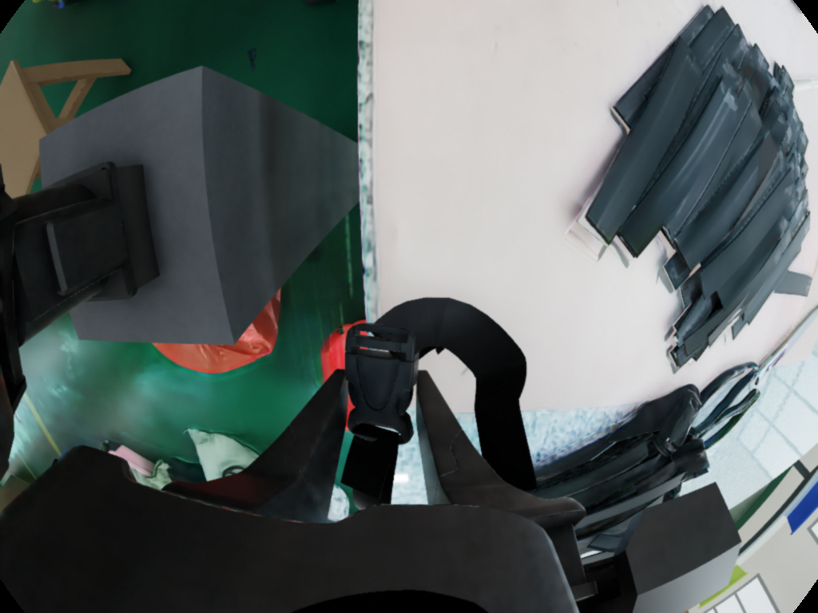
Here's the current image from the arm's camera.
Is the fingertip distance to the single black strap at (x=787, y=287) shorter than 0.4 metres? yep
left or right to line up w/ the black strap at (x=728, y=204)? Right, no doubt.
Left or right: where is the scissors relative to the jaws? The scissors? right.
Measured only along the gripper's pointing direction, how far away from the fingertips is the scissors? Looks like 0.036 metres.
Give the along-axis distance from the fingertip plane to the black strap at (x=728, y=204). 0.041 metres or so.
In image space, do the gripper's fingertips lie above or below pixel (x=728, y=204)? The gripper's fingertips appear below pixel (x=728, y=204) in the picture.
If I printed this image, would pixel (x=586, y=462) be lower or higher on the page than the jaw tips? Pixel (x=586, y=462) is lower in the image.
